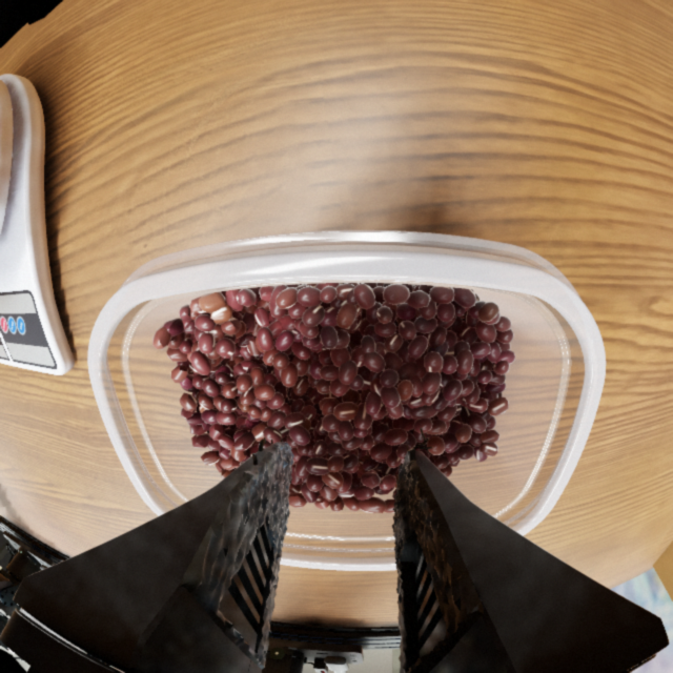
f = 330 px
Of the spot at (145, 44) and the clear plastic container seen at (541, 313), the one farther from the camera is the spot at (145, 44).
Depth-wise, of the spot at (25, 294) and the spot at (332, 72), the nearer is the spot at (332, 72).
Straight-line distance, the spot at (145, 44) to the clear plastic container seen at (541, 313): 21.9 centimeters.
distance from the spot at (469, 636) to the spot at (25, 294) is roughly 24.4 centimeters
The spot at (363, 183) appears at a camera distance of 12.8 centimeters.
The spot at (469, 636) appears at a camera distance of 2.7 centimeters.
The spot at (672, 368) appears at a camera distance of 14.1 centimeters.
